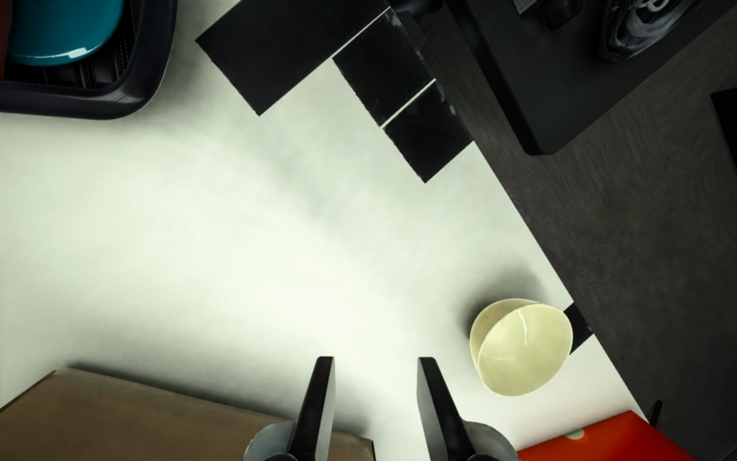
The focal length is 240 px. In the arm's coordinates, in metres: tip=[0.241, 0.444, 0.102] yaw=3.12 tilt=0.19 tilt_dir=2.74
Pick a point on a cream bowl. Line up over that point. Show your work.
Cream bowl: at (517, 337)
Spot straight below the gripper: (352, 282)
Offset right in the image ~ 0.149 m
Offset up in the image ~ -0.065 m
Image right, in the arm's axes = (cos(yaw), sin(yaw)) = (cos(3.12), sin(3.12)) = (-1.000, 0.022)
Image up, in the arm's axes = (-sin(yaw), cos(yaw)) = (-0.022, -1.000)
Move = offset right * image right + offset up * image up = 0.149 * (-1.000, 0.022) + (-0.065) * (-0.022, -1.000) = (-0.148, 0.068) m
New position = tip + move = (0.241, 0.444) + (-0.148, 0.068) = (0.093, 0.512) m
Length of the move = sqrt((-0.148)**2 + 0.068**2) = 0.163 m
Lined up to begin with (within 0.02 m)? 0.163 >= 0.02, so no
